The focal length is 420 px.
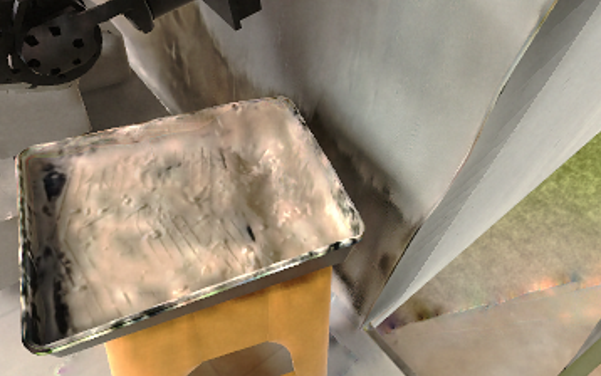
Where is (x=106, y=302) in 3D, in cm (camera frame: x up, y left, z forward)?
(-12.0, 19.9, 46.4)

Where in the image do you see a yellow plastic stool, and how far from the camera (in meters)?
(143, 371), 0.527 meters

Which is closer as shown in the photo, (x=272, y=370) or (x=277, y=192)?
(x=277, y=192)

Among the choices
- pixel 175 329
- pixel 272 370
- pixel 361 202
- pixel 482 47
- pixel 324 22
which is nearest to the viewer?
pixel 482 47

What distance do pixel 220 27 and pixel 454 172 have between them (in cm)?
59.0

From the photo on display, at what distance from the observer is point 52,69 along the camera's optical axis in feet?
0.931

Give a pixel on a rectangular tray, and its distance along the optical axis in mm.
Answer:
(284, 272), 489 mm

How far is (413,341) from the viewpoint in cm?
104.7

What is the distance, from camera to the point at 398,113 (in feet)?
1.897

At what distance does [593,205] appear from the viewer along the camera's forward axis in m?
1.427

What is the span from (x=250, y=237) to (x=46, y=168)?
0.273 m

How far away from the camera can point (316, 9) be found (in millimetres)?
614

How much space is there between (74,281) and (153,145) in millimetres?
211

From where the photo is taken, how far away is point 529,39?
0.379m

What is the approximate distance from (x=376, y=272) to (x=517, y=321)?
0.599 m

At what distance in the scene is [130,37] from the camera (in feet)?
4.530

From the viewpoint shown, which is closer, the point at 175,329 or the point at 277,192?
the point at 175,329

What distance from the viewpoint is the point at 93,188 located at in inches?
21.93

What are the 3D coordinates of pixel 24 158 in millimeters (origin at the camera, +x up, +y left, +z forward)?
(36, 332, 552)
